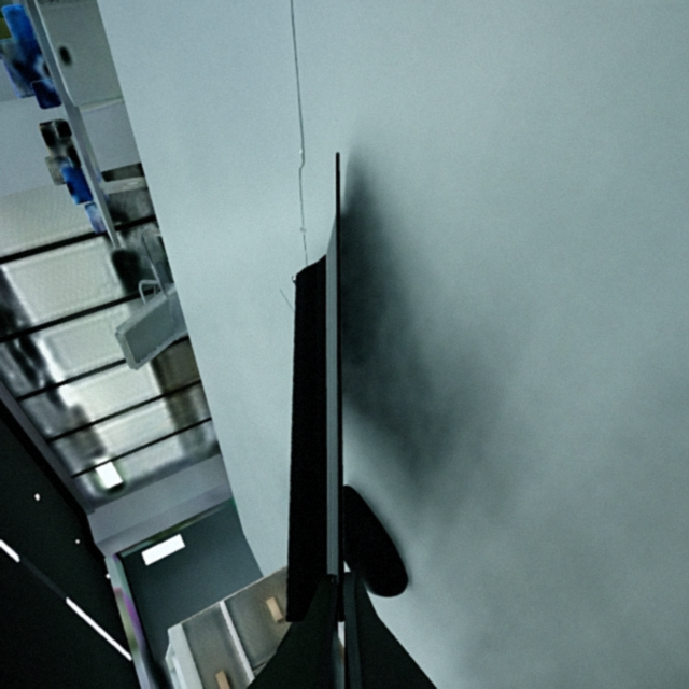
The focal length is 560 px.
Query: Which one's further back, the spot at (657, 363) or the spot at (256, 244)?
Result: Looks like the spot at (256, 244).
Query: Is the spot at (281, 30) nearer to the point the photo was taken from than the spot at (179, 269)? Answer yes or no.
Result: yes
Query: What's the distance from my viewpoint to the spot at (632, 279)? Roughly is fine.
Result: 6 in or so.
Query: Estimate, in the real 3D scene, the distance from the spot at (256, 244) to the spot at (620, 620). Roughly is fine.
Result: 15 in or so.
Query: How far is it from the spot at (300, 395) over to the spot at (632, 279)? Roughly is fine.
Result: My estimate is 7 in.
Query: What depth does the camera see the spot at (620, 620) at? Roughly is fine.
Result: Around 9 in.
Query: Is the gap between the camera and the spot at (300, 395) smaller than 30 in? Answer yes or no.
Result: yes
